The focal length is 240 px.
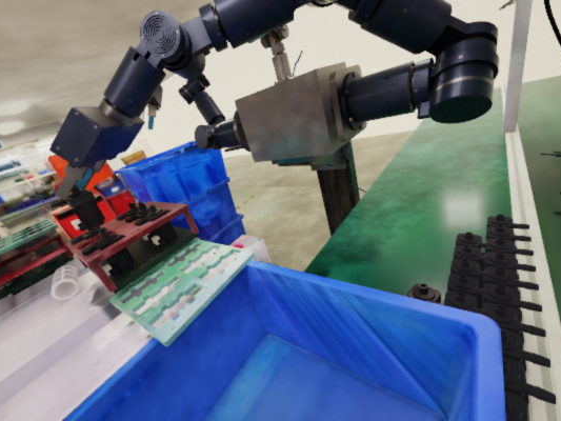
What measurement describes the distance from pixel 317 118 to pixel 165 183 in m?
0.753

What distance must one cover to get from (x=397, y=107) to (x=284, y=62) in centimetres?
32.8

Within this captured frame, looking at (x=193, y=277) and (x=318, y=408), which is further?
(x=193, y=277)

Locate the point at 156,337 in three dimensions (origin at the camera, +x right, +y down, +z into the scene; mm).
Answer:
(-166, 169, 305)

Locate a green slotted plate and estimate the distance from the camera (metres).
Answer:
(12, 240), 0.546 metres

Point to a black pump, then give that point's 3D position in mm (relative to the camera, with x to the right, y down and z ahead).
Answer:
(86, 218), at (-362, 15, 420)

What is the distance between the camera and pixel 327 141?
0.623 metres

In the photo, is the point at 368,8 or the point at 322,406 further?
the point at 368,8

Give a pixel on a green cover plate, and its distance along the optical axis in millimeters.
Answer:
(173, 298), 367 millimeters

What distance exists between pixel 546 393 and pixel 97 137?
24.67 inches

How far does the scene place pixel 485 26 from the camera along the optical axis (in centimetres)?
44.8

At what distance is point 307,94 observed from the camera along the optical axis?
0.590 m

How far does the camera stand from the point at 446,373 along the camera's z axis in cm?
27.3

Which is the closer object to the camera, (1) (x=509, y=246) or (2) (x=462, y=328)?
(2) (x=462, y=328)

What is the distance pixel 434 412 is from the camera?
30.7cm

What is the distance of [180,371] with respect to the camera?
0.330 metres

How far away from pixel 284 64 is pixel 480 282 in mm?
672

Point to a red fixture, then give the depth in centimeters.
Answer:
(157,254), 46.5 centimeters

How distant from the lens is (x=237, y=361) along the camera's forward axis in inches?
15.98

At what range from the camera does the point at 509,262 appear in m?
0.441

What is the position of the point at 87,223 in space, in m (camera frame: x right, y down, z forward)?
(-0.362, 0.025, 0.422)
